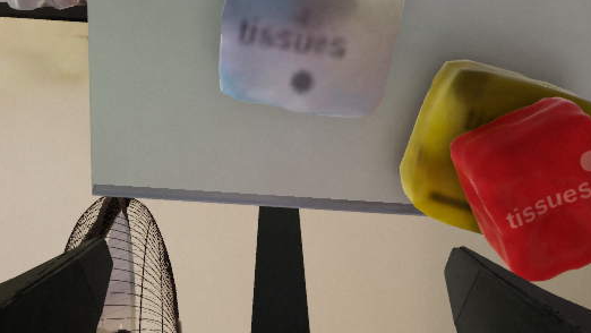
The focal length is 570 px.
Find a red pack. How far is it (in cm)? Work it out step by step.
Position in the image: (562, 164)
Endpoints: (512, 112), (581, 268)
Size in pixels = sqrt((581 - 512)^2 + (268 - 112)^2) = 171 px
Real size ≈ 9.1 cm
Depth = focal length * real size / size in pixels = 570 * 9.1 / 171 = 30.3 cm
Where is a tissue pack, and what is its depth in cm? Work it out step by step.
Position in the image: (290, 49)
Endpoints: (223, 8), (395, 41)
Size in pixels = sqrt((395 - 223)^2 + (41 - 8)^2) = 175 px
Real size ≈ 10.4 cm
Depth = focal length * real size / size in pixels = 570 * 10.4 / 175 = 33.9 cm
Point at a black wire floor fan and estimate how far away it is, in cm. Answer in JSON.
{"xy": [122, 295], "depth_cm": 76.6}
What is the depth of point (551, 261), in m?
0.305
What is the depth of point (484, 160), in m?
0.298
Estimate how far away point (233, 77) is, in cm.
34.3
